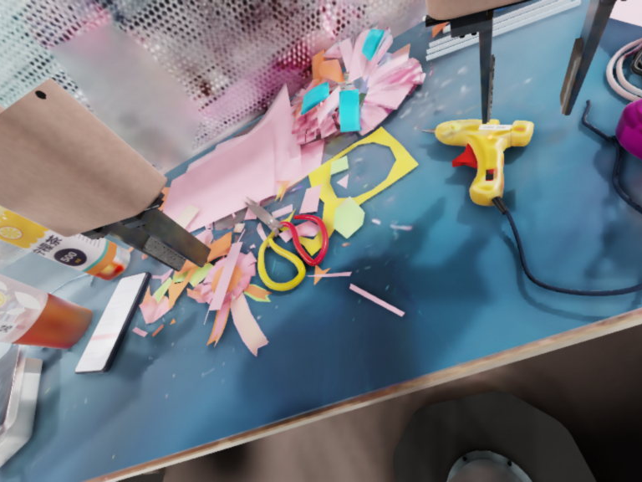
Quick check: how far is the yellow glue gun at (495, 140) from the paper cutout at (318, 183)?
Roughly 235 mm.
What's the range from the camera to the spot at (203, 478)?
Roughly 1066 mm.
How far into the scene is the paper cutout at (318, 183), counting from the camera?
Roughly 427 mm.
